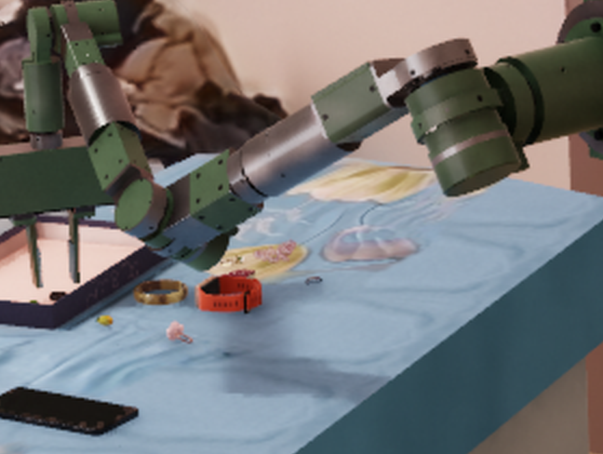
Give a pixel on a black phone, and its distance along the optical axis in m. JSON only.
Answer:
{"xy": [7, 407], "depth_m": 4.152}

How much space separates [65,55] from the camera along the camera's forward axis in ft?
14.441

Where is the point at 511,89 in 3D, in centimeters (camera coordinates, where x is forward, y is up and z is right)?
(397.8, 13.8, 21.0)

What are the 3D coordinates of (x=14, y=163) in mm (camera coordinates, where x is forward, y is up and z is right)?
(4444, 71, -321)

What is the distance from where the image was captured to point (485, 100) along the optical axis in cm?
395.2

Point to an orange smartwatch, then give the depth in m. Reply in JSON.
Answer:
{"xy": [247, 297], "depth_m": 4.440}

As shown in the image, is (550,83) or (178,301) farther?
(178,301)

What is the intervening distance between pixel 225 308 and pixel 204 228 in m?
0.272

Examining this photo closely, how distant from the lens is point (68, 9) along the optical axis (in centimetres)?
441.9

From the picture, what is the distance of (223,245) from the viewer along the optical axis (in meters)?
4.231

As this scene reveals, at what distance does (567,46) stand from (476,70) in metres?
0.128

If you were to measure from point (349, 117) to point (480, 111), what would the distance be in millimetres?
151

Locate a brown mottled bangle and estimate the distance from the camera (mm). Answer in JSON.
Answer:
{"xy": [150, 299], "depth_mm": 4486}

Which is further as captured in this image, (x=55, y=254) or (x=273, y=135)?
(x=55, y=254)

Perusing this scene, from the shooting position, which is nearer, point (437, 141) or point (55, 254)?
point (437, 141)

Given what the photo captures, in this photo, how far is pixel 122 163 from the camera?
4.219 meters

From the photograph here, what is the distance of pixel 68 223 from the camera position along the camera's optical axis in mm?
4730

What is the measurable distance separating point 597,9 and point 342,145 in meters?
0.299

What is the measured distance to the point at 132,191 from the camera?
4205mm

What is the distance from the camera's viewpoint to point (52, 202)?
14.662ft
